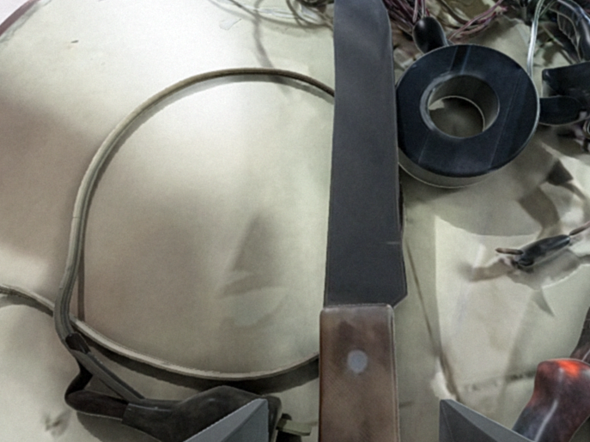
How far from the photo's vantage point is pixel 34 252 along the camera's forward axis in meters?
0.159

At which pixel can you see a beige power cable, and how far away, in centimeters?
(72, 263), 14.7 centimeters

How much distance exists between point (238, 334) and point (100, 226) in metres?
0.090

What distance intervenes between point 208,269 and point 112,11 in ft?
0.705

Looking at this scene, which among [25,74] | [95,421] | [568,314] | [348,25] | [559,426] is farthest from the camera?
[25,74]

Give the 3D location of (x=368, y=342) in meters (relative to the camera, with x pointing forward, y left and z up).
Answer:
(0.093, -0.027, -0.042)

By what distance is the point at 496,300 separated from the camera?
4.30 inches

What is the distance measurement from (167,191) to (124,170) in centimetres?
3.0

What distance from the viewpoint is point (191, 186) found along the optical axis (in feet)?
0.523

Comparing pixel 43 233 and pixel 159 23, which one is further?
pixel 159 23

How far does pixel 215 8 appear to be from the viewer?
0.217 m

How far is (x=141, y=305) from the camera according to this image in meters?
0.139

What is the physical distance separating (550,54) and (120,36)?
0.291 metres

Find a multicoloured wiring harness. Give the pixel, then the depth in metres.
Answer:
[566,88], 0.121 metres

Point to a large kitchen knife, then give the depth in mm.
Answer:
(367,371), 90 mm

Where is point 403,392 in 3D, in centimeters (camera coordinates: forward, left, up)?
(10.5, -4.4, -6.8)

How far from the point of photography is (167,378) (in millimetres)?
125

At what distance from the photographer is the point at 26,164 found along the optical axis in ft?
0.598

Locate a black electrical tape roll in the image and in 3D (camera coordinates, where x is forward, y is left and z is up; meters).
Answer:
[490,72], at (0.122, -0.099, 0.074)

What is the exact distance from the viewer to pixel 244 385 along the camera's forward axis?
4.64 inches

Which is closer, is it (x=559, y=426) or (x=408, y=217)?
(x=559, y=426)
